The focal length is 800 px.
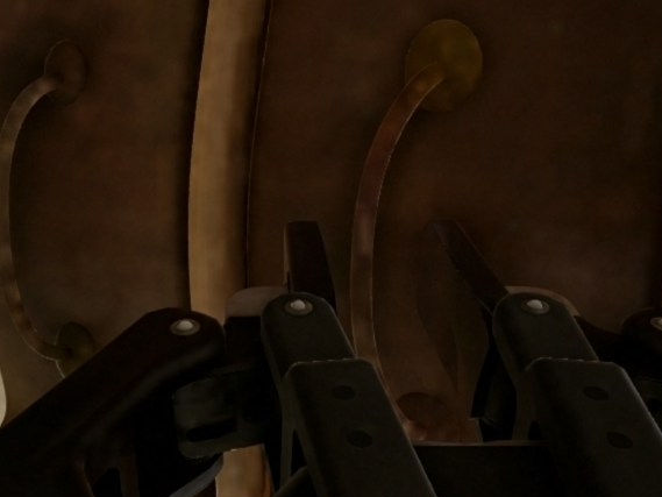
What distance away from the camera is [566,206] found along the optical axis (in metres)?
0.178

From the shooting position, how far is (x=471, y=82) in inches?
7.30

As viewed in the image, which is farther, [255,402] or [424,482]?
[255,402]

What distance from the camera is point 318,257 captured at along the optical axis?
15.2cm

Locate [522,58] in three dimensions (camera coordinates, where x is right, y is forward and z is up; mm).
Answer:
(42, 184, 42)

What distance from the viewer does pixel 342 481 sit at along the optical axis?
0.085 m

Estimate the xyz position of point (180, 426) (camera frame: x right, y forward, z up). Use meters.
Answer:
(-0.023, 0.120, -0.027)

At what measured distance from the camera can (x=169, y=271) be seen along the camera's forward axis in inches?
8.85

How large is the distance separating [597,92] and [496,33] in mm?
26

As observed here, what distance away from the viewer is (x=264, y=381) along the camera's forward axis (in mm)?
124

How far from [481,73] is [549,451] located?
10.7 cm

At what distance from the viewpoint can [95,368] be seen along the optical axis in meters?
0.108

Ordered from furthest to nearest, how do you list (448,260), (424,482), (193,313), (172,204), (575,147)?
(172,204) > (575,147) > (448,260) > (193,313) > (424,482)

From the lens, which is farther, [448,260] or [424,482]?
[448,260]

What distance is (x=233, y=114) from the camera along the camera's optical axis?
0.204 metres

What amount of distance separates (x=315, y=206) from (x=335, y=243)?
1.1cm

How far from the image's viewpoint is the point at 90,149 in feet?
0.759

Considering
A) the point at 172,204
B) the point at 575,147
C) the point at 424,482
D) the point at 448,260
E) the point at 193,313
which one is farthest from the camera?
the point at 172,204

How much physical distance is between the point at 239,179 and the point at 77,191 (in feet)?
0.189

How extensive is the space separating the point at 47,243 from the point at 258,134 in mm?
83

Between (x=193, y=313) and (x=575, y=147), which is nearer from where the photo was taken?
(x=193, y=313)

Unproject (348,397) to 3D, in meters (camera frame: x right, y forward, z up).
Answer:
(0.002, 0.099, -0.018)
